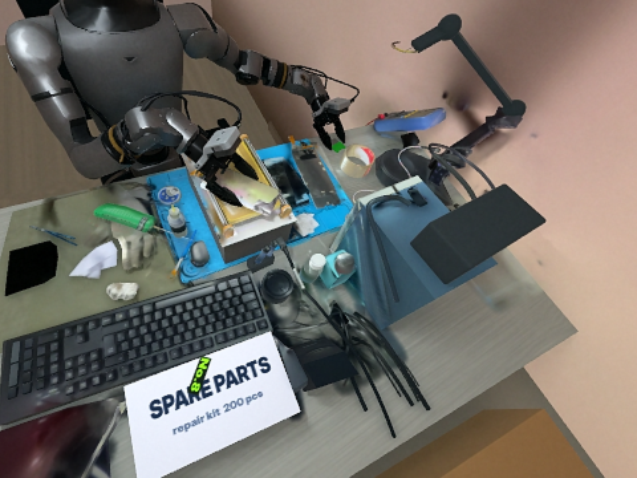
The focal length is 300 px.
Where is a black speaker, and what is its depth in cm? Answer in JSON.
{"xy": [319, 353], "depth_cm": 51.9}
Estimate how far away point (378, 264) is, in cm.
55.6
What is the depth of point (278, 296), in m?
0.599
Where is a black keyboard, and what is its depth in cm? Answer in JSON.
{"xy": [165, 329], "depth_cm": 56.1}
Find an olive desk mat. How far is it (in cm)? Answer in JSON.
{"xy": [84, 295], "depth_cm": 59.2}
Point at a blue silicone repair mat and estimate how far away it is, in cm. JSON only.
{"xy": [189, 272], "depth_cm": 63.9}
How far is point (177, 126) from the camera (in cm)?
52.2
